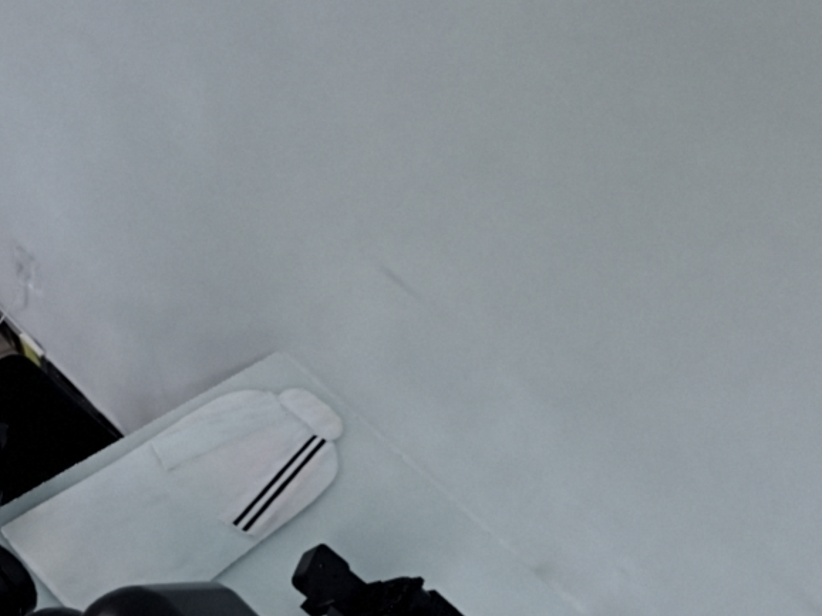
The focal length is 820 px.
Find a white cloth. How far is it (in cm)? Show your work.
Position in the image: (265, 480)
Endpoints: (48, 588), (336, 414)
Span in pixels = √((336 − 48)² + (588 − 414)²) = 336 px
True span ≈ 50.7 cm
Distance = focal length × true span ÷ span in pixels = 820 × 50.7 ÷ 336 = 123.7 cm
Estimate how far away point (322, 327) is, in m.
1.42
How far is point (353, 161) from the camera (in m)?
1.22
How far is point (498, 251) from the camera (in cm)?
111.3
